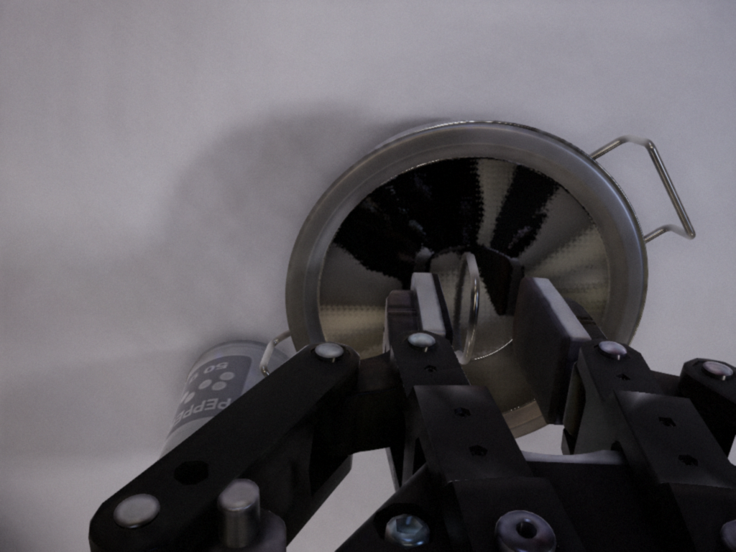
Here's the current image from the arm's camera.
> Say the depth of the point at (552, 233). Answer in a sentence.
From the viewpoint of this photo, the point at (552, 233) is 174 millimeters away.
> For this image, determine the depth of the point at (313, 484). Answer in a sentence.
From the lens, the point at (313, 484) is about 117 millimeters away.
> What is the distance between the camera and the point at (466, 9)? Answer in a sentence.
Relative to the camera, the point at (466, 9) sits at a depth of 186 millimeters.
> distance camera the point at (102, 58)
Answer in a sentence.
In this image, the depth of the point at (102, 58) is roughly 191 millimeters.
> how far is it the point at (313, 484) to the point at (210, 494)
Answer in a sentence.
A straight line from the point at (313, 484) to the point at (210, 494) would be 35 millimeters long.
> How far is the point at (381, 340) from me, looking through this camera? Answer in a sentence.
Relative to the camera, the point at (381, 340) sits at a depth of 186 millimeters.
